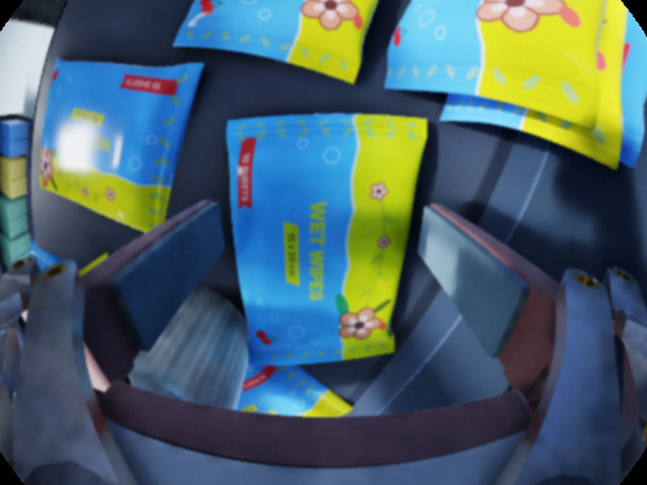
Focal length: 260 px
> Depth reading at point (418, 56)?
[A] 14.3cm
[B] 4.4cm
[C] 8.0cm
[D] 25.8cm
C
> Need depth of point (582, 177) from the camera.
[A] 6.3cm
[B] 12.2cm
A
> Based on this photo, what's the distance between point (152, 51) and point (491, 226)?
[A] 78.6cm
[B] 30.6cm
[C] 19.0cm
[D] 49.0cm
C
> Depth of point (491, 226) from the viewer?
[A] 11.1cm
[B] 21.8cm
A
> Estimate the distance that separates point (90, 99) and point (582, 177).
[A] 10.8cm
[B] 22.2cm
B
